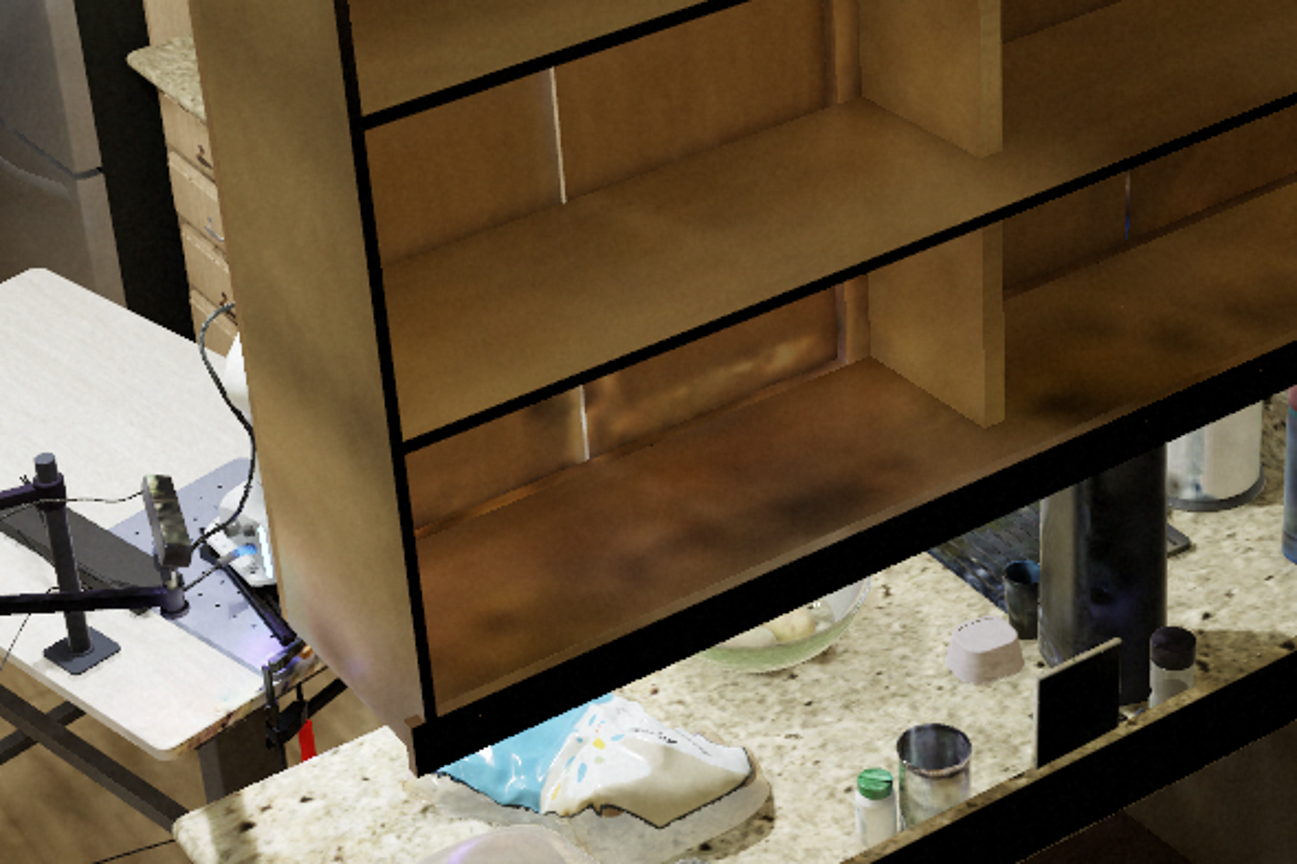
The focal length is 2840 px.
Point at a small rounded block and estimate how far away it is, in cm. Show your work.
Position in the image: (972, 645)
Opposite edges: (945, 663), (1017, 639)
Span in the image = sqrt((1017 - 945)^2 + (663 - 639)^2) = 76 px
True span: about 9.6 cm
Depth = focal length * true span / span in the image = 2840 * 9.6 / 76 = 358.7 cm
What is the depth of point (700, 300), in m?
2.686
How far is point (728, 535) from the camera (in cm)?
290.6
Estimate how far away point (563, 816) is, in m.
3.263
